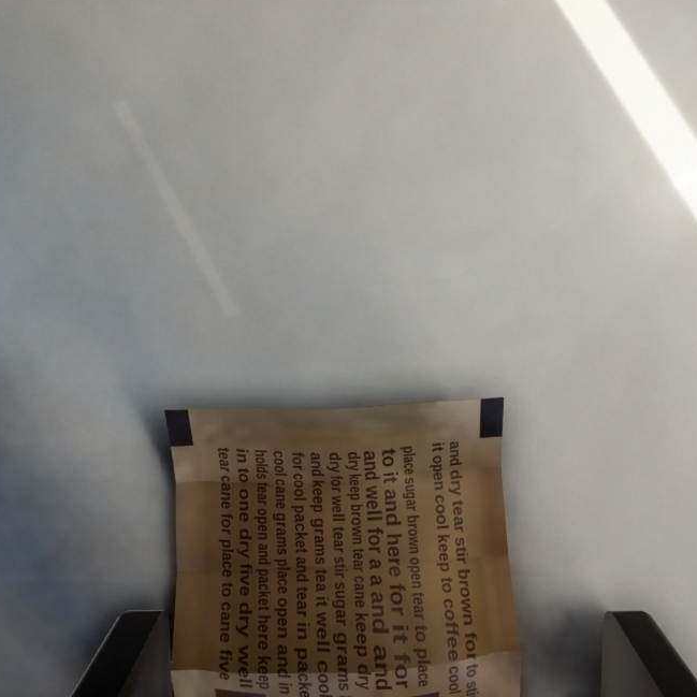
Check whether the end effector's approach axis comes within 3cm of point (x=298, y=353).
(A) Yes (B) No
B
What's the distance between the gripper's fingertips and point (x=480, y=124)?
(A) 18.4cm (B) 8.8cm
B
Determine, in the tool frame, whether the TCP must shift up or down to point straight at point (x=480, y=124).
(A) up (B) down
A
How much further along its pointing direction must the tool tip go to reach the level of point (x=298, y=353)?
0.6cm
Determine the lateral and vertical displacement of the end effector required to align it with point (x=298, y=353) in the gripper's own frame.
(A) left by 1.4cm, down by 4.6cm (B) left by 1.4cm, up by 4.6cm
B
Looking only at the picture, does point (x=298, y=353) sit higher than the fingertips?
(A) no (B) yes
B
